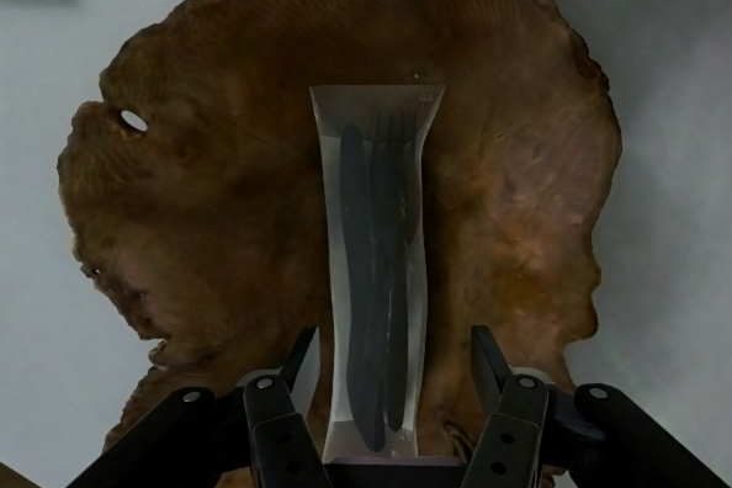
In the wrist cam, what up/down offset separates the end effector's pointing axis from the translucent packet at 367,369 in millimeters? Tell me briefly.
Approximately 26 millimetres down.
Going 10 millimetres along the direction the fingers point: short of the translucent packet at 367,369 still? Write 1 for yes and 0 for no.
1
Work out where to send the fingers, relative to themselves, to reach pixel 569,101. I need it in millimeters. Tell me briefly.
That's 76 millimetres right, 100 millimetres up and 23 millimetres forward.
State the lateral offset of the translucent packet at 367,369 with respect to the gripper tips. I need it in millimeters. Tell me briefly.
Roughly 13 millimetres left for the translucent packet at 367,369.
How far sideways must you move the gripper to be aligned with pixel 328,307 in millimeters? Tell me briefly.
Probably 37 millimetres left.
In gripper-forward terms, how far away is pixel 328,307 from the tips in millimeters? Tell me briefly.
About 52 millimetres.
